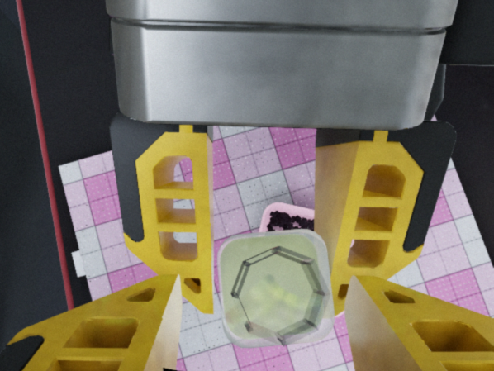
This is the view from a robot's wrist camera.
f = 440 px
Is the gripper's aim off the point at <202, 186> by no more than 1.4 inches?
Yes
Quick check: fingertips to the point at <99, 166>, along the approach axis, how far (inches)? Roughly is fine. Spell it out.
Five inches
The gripper needs to line up with the point at <99, 166>; what side-to-side move does that take (inches)? Roughly is fine. Spell it out.
Three inches left
Which is closer to the end-of-arm tool, the point at <387, 185> or the small jar at pixel <268, 273>?
The small jar at pixel <268, 273>
